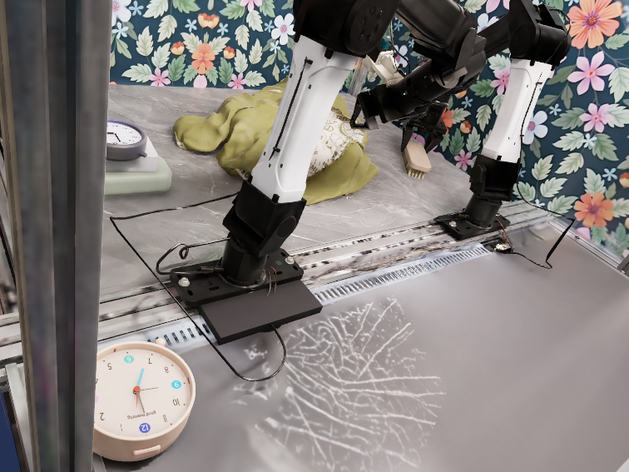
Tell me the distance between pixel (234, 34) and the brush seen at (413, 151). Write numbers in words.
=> sixty centimetres
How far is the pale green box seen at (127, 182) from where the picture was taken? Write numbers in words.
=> seventy-seven centimetres
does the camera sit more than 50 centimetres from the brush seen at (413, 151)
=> yes
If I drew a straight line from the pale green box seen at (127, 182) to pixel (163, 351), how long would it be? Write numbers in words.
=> thirty-seven centimetres
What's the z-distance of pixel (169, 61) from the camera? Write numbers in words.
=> one hundred twenty-four centimetres
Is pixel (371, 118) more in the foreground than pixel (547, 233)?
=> yes
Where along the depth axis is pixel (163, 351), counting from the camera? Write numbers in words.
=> fifty-one centimetres
